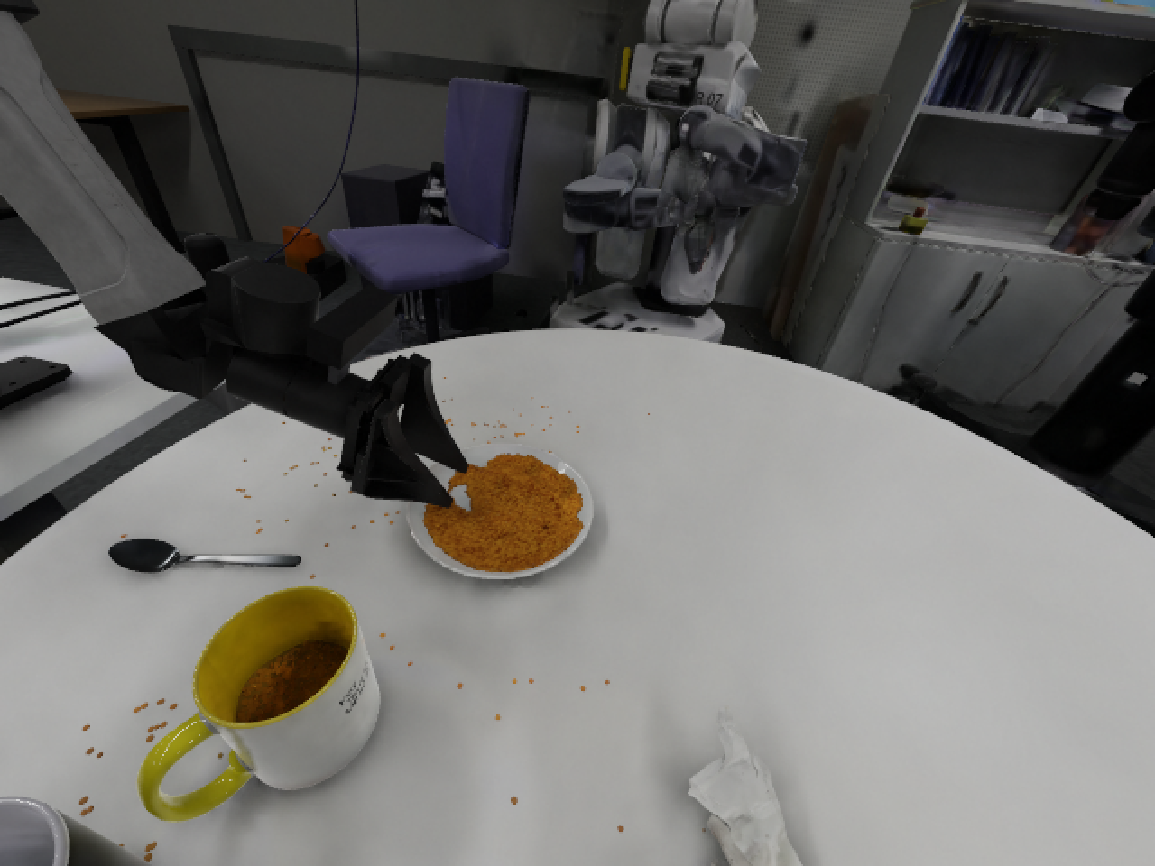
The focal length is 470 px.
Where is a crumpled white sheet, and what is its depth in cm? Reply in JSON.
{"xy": [729, 792], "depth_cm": 28.9}
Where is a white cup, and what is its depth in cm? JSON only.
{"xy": [316, 704], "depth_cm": 24.9}
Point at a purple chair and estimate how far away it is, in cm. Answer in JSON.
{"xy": [450, 251], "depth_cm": 165.1}
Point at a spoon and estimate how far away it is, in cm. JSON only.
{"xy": [156, 561], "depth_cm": 40.5}
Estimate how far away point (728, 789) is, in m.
0.290
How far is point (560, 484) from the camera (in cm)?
51.6
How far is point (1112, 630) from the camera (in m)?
0.444
